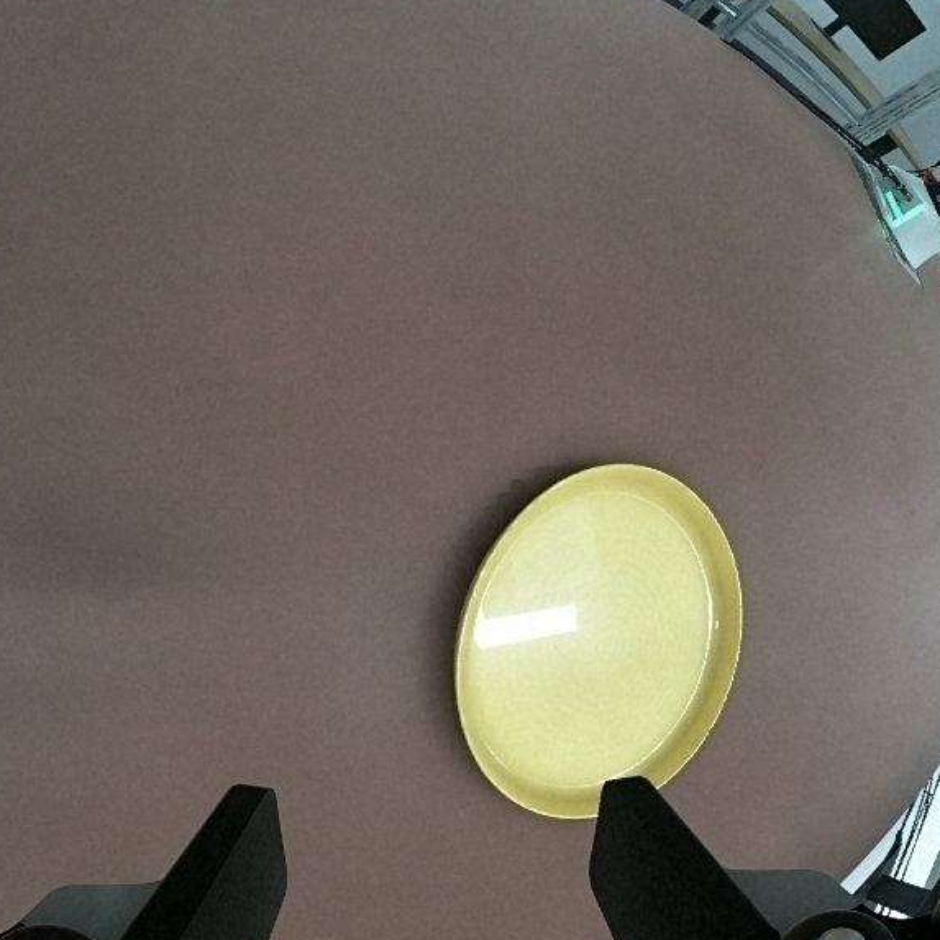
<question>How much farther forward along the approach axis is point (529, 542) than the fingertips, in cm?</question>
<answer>Looks like 16 cm.</answer>
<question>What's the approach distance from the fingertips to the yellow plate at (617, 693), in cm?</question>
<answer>I'd say 17 cm.</answer>
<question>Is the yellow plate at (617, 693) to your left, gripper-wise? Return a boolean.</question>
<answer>False</answer>
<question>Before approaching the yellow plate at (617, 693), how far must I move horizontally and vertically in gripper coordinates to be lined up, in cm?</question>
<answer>The gripper should go 10 cm right and 5 cm down.</answer>
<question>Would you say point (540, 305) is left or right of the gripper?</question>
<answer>Right, that's it.</answer>
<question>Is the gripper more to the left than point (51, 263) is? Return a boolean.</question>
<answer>False</answer>
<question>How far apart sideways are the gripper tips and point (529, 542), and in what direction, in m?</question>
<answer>0.05 m right, roughly.</answer>
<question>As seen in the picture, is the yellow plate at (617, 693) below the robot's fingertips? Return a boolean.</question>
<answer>False.</answer>
